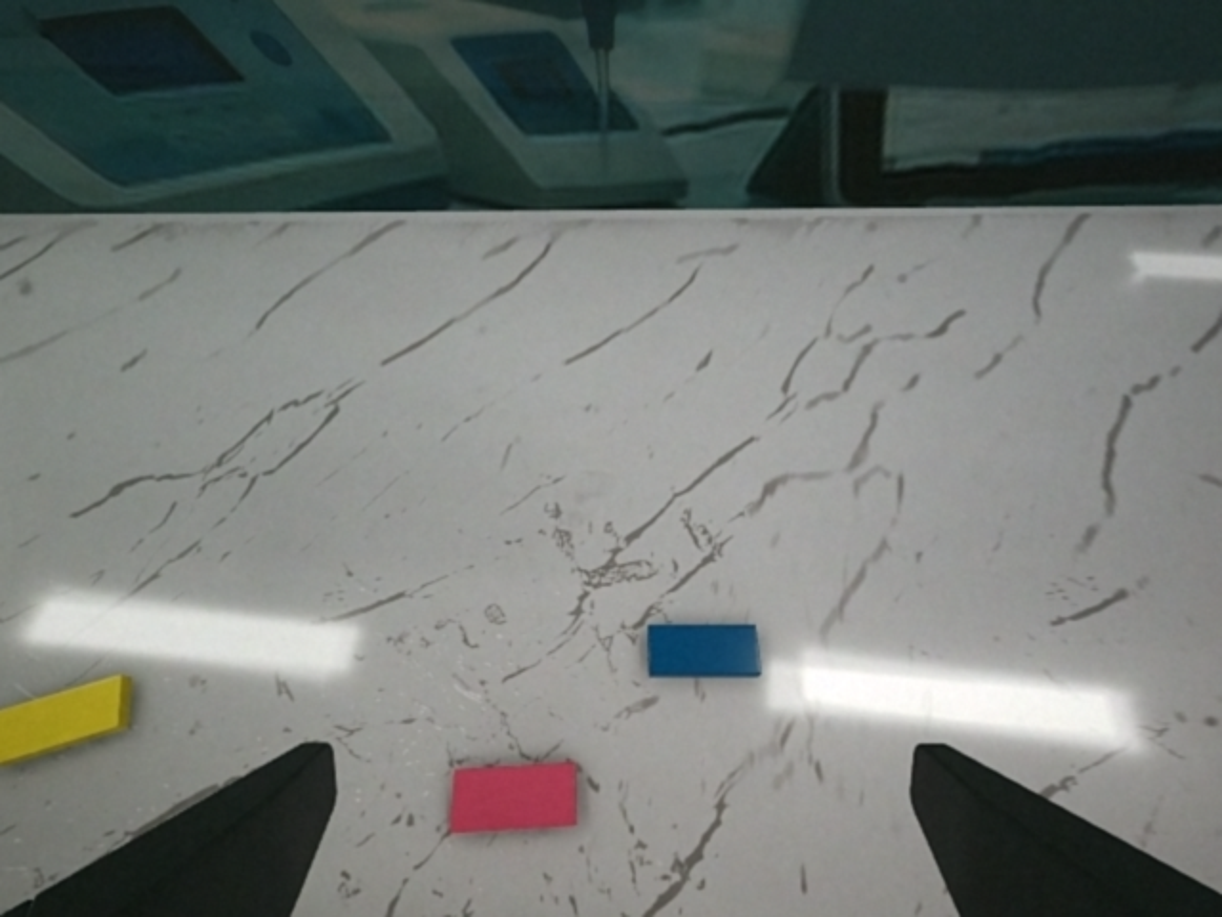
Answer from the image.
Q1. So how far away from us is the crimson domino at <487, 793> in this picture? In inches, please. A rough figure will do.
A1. 8 inches from the camera.

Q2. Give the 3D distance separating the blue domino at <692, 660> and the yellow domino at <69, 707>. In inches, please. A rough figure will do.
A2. About 9 inches.

